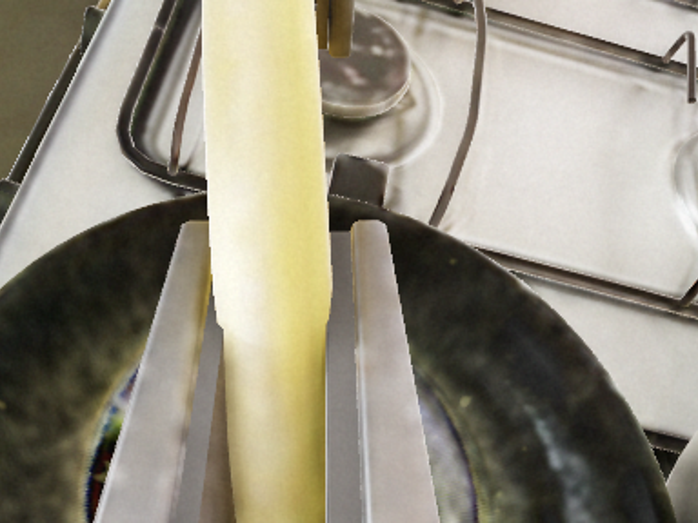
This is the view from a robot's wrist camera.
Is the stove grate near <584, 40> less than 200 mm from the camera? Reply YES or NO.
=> NO.
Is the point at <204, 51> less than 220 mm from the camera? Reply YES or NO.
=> YES.
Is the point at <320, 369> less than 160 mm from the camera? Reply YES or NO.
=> YES.
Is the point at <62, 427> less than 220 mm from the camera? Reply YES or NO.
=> NO.
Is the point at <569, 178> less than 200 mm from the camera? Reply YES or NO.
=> NO.
